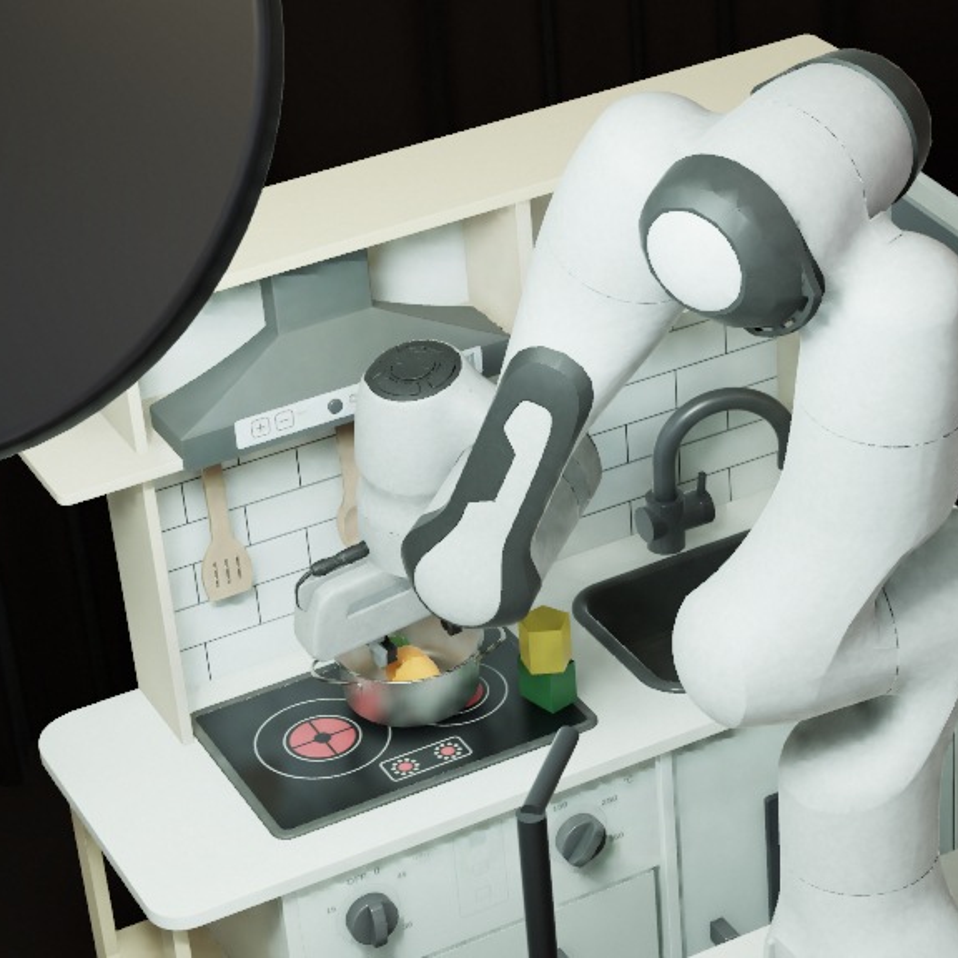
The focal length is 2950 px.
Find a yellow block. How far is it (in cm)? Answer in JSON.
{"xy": [551, 649], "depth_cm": 226.7}
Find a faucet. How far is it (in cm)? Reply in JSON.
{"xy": [667, 433], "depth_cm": 243.7}
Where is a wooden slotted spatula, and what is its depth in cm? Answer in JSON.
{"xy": [218, 506], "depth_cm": 229.1}
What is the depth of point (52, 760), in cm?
230.7
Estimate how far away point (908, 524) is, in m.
1.842
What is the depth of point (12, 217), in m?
1.176
